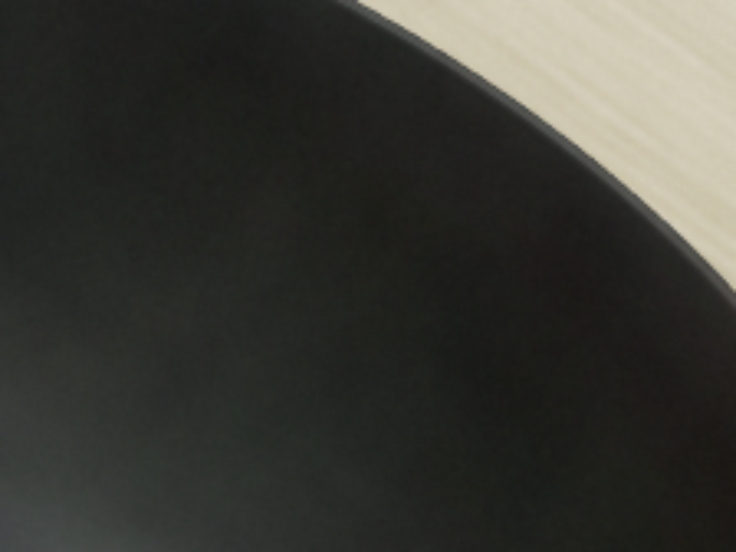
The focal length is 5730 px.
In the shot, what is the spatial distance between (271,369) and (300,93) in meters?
0.03

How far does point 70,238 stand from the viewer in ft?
1.70

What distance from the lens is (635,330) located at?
0.49 meters

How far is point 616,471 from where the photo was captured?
1.623ft

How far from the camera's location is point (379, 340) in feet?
1.67

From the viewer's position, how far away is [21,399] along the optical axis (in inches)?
20.48

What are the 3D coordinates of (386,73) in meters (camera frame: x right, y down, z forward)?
(0.002, -0.018, 0.507)

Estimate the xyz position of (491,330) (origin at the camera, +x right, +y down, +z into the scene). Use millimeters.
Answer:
(11, 5, 504)

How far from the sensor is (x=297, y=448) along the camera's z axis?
1.686ft

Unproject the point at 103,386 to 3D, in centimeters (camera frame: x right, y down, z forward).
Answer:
(-2.4, 1.0, 51.9)

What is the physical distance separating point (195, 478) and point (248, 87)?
0.118ft

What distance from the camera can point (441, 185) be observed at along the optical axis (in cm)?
50.6

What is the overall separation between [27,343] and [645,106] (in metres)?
0.14

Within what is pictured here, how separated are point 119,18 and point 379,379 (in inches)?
1.57

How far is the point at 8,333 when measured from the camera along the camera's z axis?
520 mm

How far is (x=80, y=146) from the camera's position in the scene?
516mm
